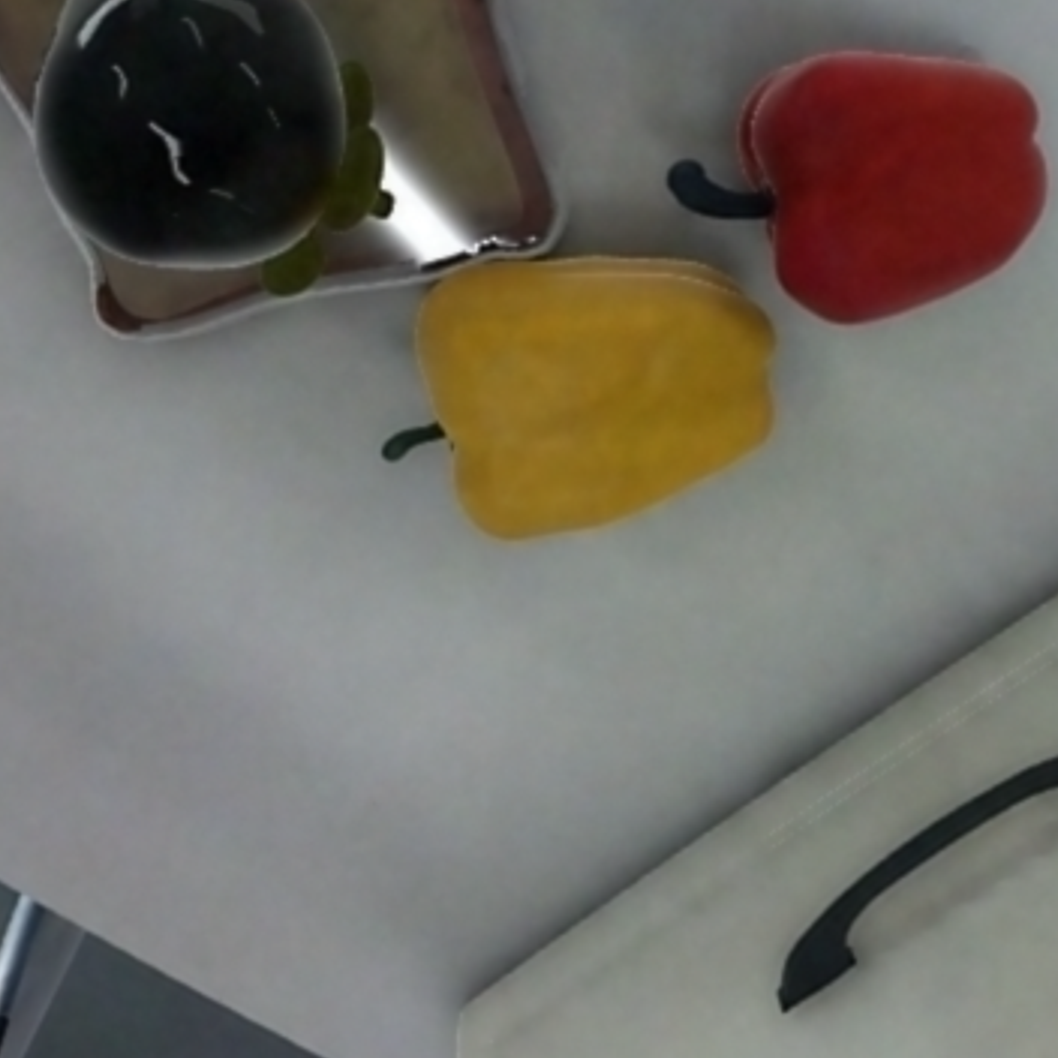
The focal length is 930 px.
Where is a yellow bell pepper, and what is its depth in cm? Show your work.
Location: (626, 341)
Endpoints: (429, 398), (775, 398)
Apparent size = 775 − 429 = 346 px
Physical size ≈ 8.6 cm
Distance from the camera = focal length × physical size ÷ apparent size = 930 × 8.6 ÷ 346 = 23.1 cm
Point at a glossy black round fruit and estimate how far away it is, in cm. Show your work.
Location: (223, 163)
Endpoints: (91, 240), (315, 16)
Apparent size = √((315 − 91)² + (240 − 16)²) = 317 px
Physical size ≈ 6.2 cm
Distance from the camera = focal length × physical size ÷ apparent size = 930 × 6.2 ÷ 317 = 18.2 cm
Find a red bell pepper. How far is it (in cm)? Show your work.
Location: (903, 151)
Endpoints: (775, 277), (987, 66)
Apparent size = √((987 − 775)² + (277 − 66)²) = 299 px
Physical size ≈ 7.0 cm
Distance from the camera = focal length × physical size ÷ apparent size = 930 × 7.0 ÷ 299 = 21.8 cm
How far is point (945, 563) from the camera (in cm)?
31.2
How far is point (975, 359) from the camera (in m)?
0.28
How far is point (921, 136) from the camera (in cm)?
20.3
